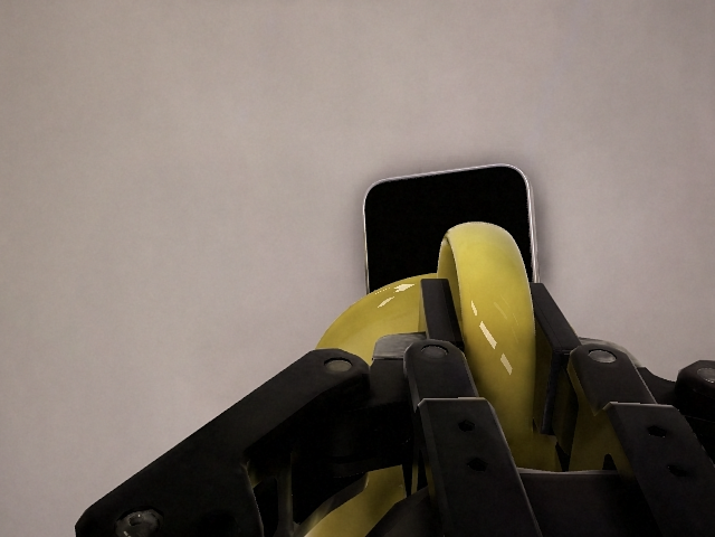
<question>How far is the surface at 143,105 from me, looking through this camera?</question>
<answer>Approximately 350 mm.</answer>
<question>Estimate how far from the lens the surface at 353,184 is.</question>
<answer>Approximately 304 mm.</answer>
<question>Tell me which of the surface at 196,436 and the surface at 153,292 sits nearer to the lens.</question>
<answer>The surface at 196,436.</answer>
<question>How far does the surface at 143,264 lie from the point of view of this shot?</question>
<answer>Approximately 345 mm.</answer>
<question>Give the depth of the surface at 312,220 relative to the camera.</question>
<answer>Approximately 311 mm.</answer>
